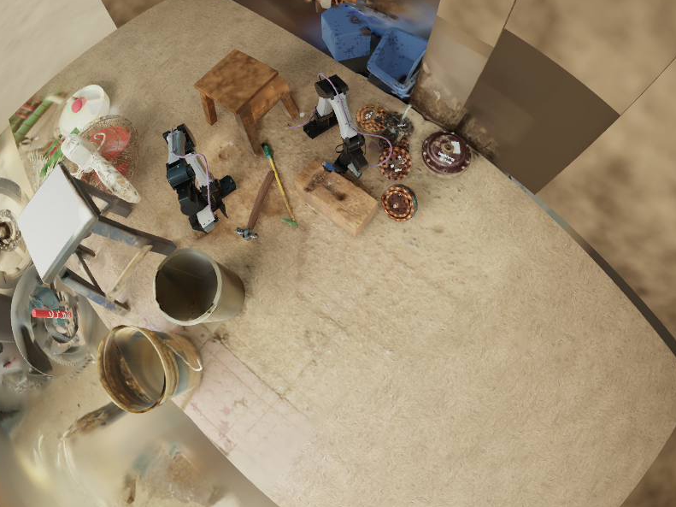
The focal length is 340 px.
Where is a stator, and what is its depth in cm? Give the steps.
Location: (400, 210)
Edges: (387, 188), (411, 217)
Span in the image = sqrt((411 - 387)^2 + (217 - 188)^2) = 38 px
Physical span: about 16.3 cm
Distance = focal length * physical span / span in the image = 340 * 16.3 / 38 = 145.8 cm
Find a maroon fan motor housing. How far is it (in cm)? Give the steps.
Location: (437, 155)
Edges: (427, 136), (464, 173)
Span in the image = sqrt((464 - 427)^2 + (173 - 136)^2) = 52 px
Physical span: about 25.1 cm
Distance = focal length * physical span / span in the image = 340 * 25.1 / 52 = 164.1 cm
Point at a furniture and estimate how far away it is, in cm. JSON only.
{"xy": [60, 208], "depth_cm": 88.4}
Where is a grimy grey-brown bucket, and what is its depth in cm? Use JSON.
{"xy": [181, 291], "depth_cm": 123.3}
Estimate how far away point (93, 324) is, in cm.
153.8
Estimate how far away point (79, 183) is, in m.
0.99
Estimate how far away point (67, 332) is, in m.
1.27
